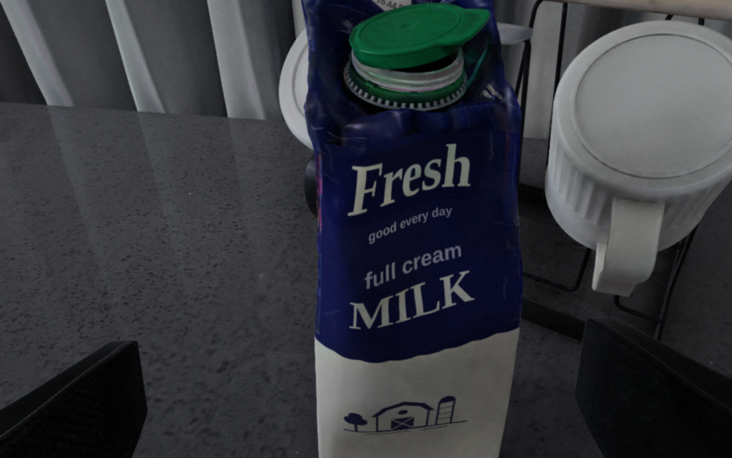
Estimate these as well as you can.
Operator: Depth reading at the spot at <472, 420>?
Robot: Looks like 7.8 inches.
Operator: Depth reading at the spot at <435, 84>?
Robot: Looks like 5.2 inches.
Operator: Depth reading at the spot at <166, 65>?
Robot: Looks like 21.6 inches.
Operator: Depth reading at the white ribbed cup at <637, 100>?
Robot: Looks like 8.2 inches.
Operator: Depth reading at the spot at <520, 415>?
Robot: Looks like 10.5 inches.
